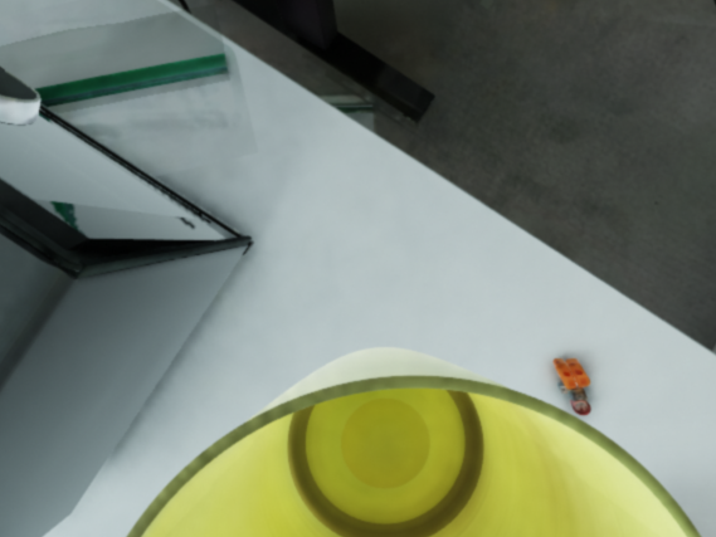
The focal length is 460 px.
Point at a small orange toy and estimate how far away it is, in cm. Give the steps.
Pixel: (574, 372)
Edge pixels: (569, 358), (579, 415)
Size in the image = √((579 - 569)² + (415 - 358)²) = 58 px
Real size ≈ 4.1 cm
Depth = focal length × real size / size in the image = 460 × 4.1 / 58 = 32.5 cm
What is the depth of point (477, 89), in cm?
112.0
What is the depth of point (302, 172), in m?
0.356
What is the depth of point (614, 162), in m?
1.114
